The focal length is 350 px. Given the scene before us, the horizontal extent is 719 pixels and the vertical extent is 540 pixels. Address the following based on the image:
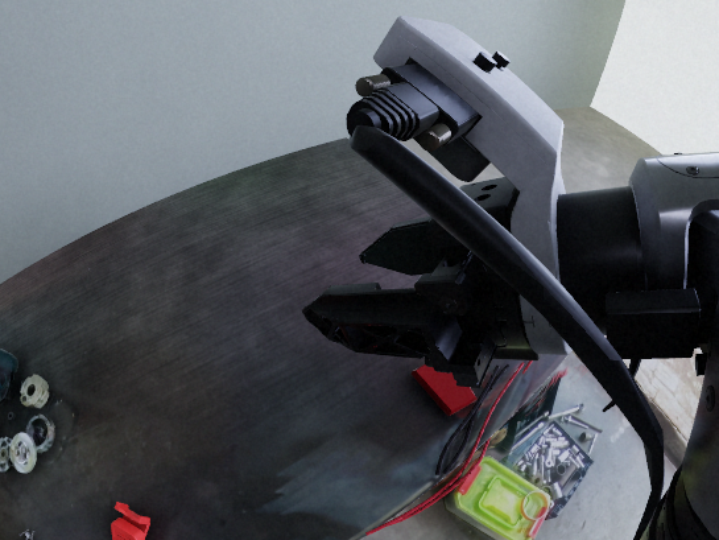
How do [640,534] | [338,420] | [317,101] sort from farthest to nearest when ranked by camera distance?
[317,101] > [338,420] > [640,534]

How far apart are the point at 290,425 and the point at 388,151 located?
282 millimetres

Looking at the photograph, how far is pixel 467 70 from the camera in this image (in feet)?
0.239

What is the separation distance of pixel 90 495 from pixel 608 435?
4.800 ft

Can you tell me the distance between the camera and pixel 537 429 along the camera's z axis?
3.255ft

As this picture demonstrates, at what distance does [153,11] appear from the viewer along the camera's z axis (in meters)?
0.938

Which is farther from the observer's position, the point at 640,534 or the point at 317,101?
the point at 317,101

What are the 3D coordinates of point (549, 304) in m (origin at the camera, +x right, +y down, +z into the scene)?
(0.029, 0.005, 0.047)

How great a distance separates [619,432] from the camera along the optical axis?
967 millimetres

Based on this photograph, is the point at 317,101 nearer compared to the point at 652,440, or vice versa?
the point at 652,440

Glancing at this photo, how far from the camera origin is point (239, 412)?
283mm

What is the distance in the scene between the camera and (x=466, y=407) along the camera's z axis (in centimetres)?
30.1

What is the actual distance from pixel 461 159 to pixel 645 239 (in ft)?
0.182

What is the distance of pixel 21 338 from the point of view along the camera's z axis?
0.293m

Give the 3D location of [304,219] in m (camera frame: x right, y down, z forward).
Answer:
(-0.074, -0.067, 0.461)

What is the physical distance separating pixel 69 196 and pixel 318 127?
4.465 ft

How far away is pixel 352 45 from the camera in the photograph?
1596 mm
